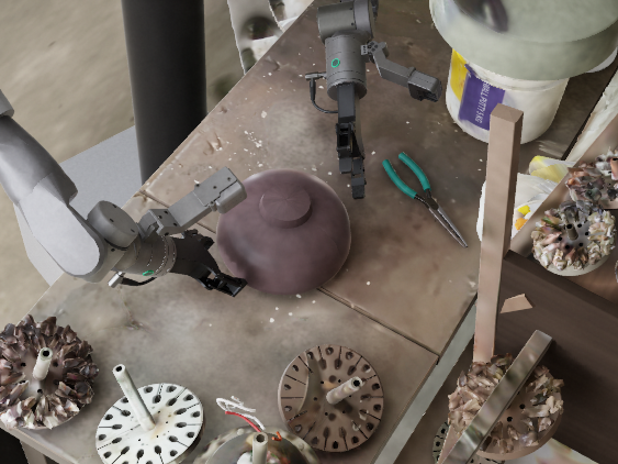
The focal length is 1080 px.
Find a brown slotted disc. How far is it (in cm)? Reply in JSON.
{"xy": [344, 417], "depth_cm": 135.8}
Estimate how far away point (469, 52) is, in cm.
146.5
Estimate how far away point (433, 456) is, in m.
1.506
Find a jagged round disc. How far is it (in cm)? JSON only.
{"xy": [56, 407], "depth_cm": 131.8}
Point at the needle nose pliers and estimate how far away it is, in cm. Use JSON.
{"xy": [429, 202], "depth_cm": 157.4}
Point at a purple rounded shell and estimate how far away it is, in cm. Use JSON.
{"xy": [279, 224], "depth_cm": 143.1}
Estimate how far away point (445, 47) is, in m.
1.758
